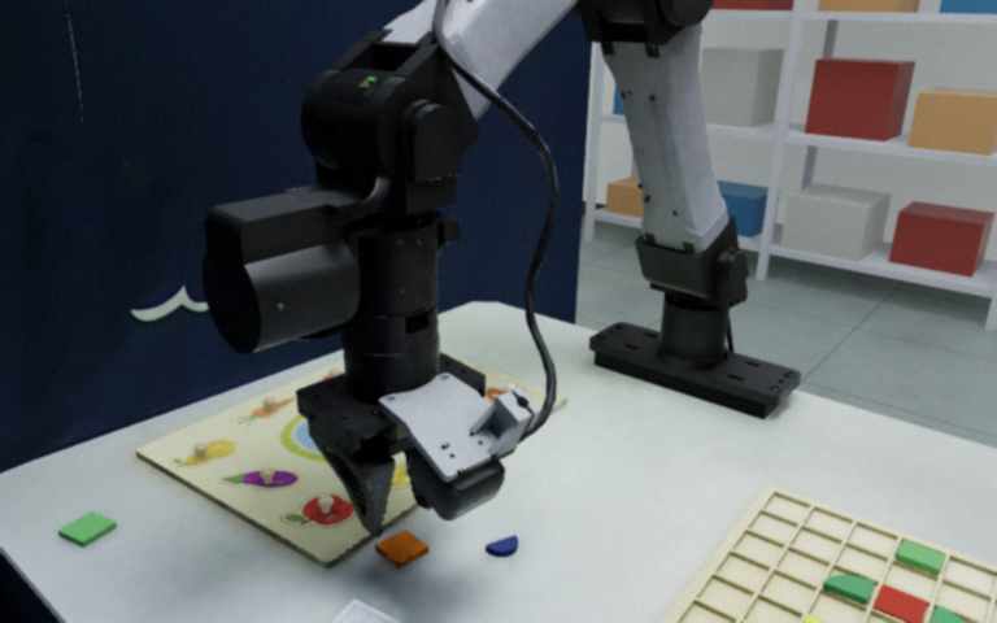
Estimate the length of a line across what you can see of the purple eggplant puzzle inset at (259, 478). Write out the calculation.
True size ≈ 6.2 cm
Opposite edges: (218, 478), (300, 478)
Size in pixels = 300 − 218 = 82 px
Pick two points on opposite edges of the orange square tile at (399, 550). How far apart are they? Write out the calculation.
True size ≈ 2.6 cm
Opposite edges: (385, 558), (419, 539)
Size in pixels = √((419 − 385)² + (558 − 539)²) = 39 px
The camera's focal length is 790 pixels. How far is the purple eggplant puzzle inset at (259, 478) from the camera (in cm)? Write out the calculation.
Depth = focal length × true size / size in pixels = 790 × 6.2 / 82 = 59.7 cm
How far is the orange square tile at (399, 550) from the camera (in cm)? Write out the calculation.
Depth = focal length × true size / size in pixels = 790 × 2.6 / 39 = 52.7 cm
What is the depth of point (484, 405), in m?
0.452
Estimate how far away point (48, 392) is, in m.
0.621
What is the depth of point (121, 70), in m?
0.603
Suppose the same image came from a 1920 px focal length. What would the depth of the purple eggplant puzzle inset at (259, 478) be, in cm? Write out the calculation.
Depth = focal length × true size / size in pixels = 1920 × 6.2 / 82 = 145.2 cm
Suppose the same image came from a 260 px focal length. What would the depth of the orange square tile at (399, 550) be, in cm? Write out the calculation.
Depth = focal length × true size / size in pixels = 260 × 2.6 / 39 = 17.3 cm
